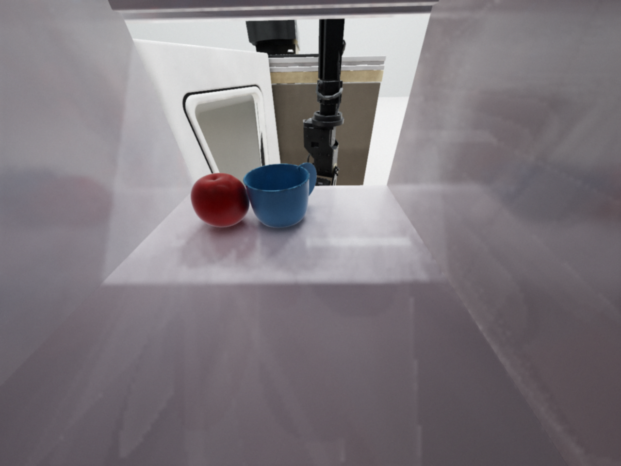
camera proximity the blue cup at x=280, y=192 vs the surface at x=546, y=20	the surface at x=546, y=20
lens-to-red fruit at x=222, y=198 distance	15.1 cm
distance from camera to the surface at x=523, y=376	8.4 cm
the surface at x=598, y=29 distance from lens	6.1 cm
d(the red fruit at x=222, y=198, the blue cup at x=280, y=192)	4.6 cm
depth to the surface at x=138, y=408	8.3 cm
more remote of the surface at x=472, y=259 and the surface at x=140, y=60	the surface at x=140, y=60
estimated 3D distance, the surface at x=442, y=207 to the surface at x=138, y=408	19.7 cm
